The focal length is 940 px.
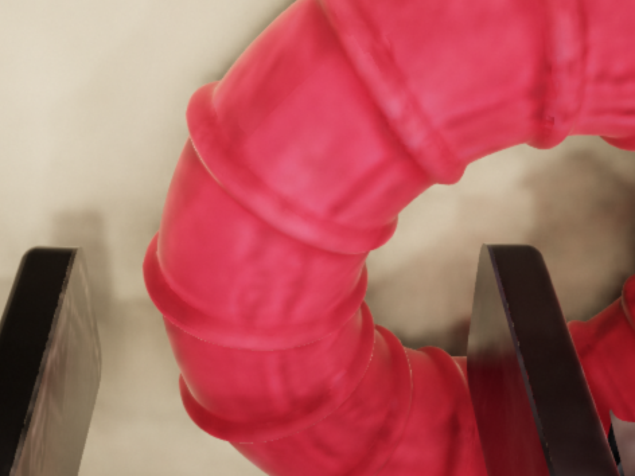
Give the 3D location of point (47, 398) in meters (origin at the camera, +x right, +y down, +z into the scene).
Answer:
(-0.028, 0.017, 0.097)

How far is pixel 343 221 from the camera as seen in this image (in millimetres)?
99

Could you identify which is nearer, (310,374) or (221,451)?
(310,374)

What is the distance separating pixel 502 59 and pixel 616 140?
0.074ft

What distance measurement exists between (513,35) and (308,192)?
0.025m

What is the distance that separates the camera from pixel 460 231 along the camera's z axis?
137 millimetres

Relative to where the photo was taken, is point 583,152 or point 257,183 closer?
point 257,183

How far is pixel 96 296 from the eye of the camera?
135mm

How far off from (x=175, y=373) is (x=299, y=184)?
2.37 inches

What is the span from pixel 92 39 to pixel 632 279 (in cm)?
8.4

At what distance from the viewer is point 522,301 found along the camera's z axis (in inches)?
4.09

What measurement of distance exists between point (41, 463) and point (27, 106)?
4.5 cm

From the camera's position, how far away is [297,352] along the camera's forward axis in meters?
0.111

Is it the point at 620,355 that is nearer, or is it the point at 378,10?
the point at 378,10

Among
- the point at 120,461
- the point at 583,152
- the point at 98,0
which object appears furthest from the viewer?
the point at 120,461

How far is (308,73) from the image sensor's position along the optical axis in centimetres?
9.4

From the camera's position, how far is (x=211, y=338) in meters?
0.106

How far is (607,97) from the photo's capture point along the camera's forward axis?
94 mm

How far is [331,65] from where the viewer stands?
0.304 ft

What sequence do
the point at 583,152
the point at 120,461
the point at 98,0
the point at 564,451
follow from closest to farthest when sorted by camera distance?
the point at 564,451 < the point at 98,0 < the point at 583,152 < the point at 120,461

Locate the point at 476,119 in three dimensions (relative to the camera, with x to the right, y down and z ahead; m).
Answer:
(0.016, -0.012, 0.094)

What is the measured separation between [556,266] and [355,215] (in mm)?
55

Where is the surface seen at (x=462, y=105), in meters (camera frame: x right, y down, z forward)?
(0.014, -0.013, 0.092)
